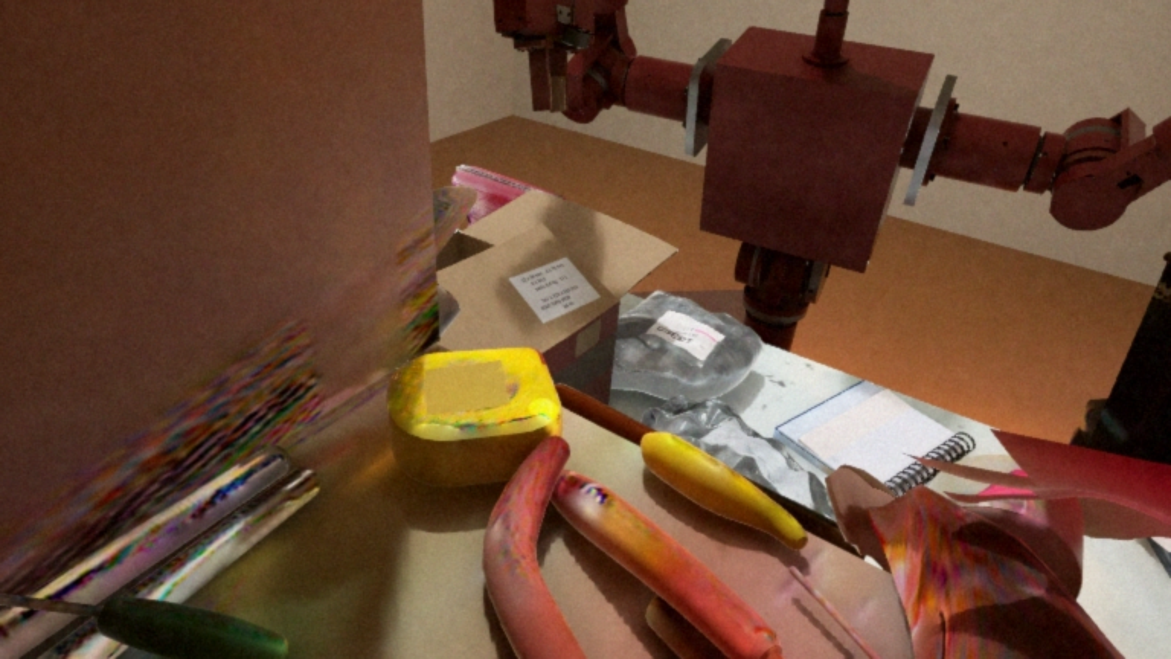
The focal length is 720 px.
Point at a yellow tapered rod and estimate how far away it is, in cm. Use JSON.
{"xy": [705, 475], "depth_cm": 30.7}
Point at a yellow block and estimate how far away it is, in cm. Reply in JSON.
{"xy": [478, 395], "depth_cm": 32.4}
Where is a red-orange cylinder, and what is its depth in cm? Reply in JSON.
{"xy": [679, 577], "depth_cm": 25.0}
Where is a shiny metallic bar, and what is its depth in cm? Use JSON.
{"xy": [134, 554], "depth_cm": 26.3}
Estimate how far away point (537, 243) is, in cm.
87.8
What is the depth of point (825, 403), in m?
0.983
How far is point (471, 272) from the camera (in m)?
0.802
